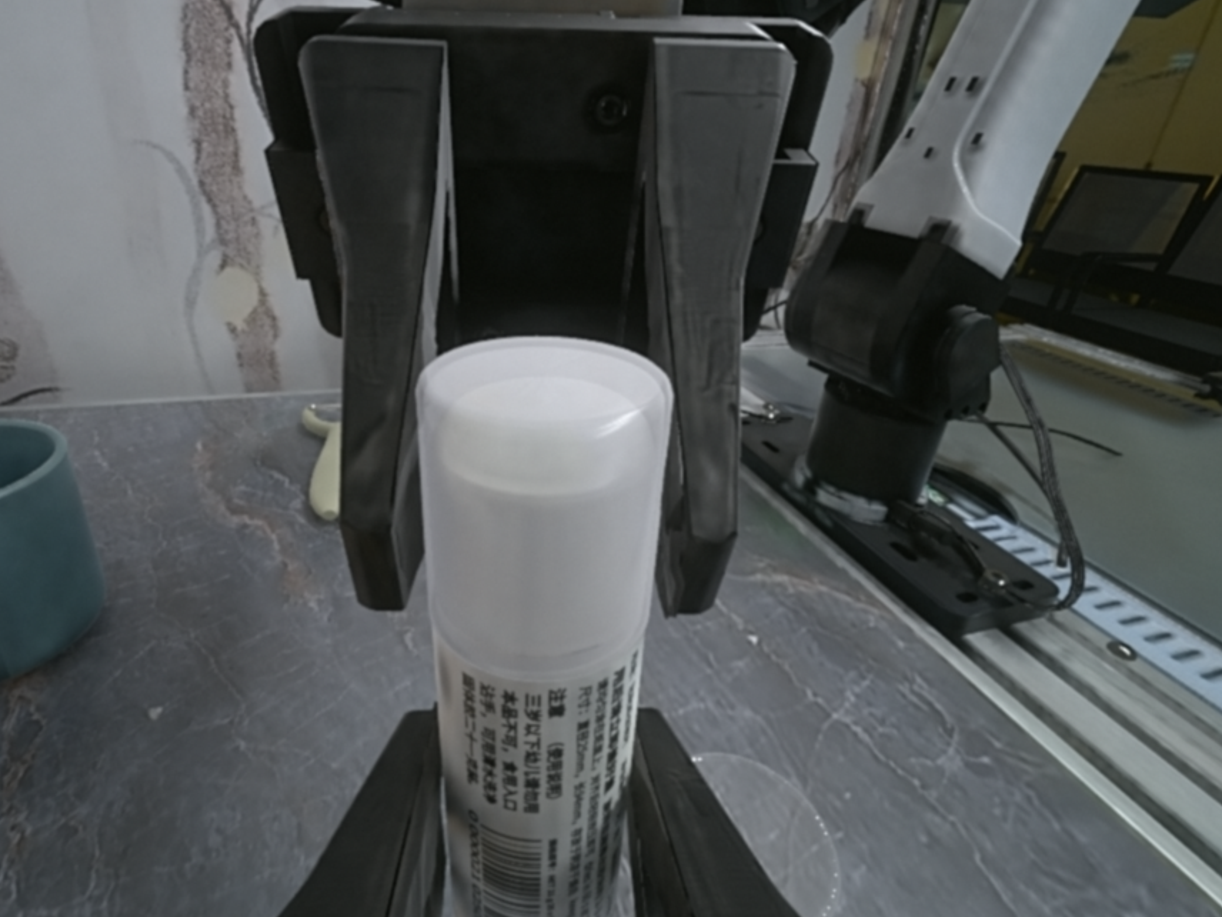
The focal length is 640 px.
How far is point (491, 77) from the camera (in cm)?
10.1
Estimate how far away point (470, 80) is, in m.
0.101
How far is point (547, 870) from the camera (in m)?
0.076
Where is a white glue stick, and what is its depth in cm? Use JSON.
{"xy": [546, 774], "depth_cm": 6.9}
